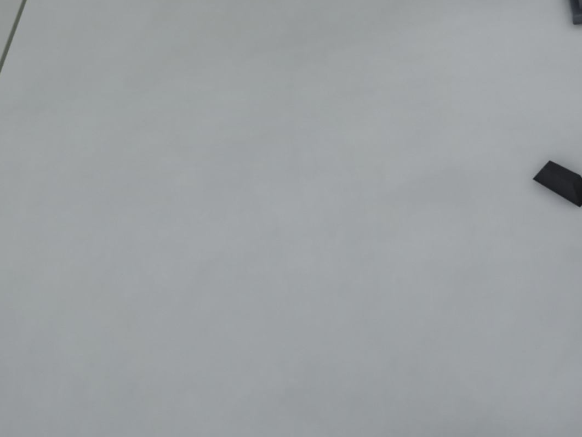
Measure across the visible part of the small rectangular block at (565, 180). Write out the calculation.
Real span ≈ 2.0 cm
Endpoints: (557, 194), (571, 171)
Apparent span = √((571 - 557)² + (194 - 171)²) = 27 px
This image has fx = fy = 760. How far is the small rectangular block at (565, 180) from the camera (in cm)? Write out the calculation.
Depth = focal length × real span / apparent span = 760 × 2.0 / 27 = 56.3 cm
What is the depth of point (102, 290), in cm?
60.9
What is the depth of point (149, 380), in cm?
54.1
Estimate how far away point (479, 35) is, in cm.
67.3
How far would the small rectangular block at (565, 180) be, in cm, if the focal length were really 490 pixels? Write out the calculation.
Depth = focal length × real span / apparent span = 490 × 2.0 / 27 = 36.3 cm
